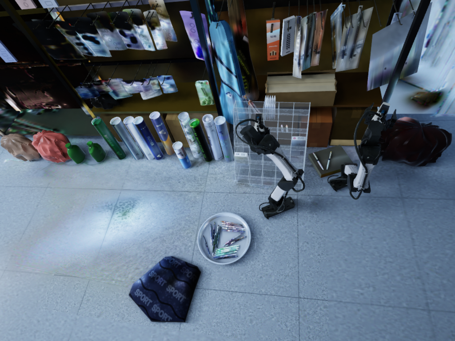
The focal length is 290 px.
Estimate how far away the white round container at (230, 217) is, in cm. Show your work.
Actual span ≈ 32.0 cm
Edge pixels: (197, 238), (251, 238)
Apparent span = 251 − 197 = 54 px
Distance = focal length × actual span / apparent span = 290 × 32.0 / 54 = 171.9 cm
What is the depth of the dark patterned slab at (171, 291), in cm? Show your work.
Actual span ≈ 33.6 cm
Edge pixels: (136, 280), (192, 298)
Apparent span = √((192 − 136)² + (298 − 280)²) = 59 px
Distance = focal length × actual span / apparent span = 290 × 33.6 / 59 = 165.2 cm
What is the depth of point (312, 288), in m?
1.526
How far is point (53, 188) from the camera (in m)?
2.156
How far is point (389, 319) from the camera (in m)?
1.403
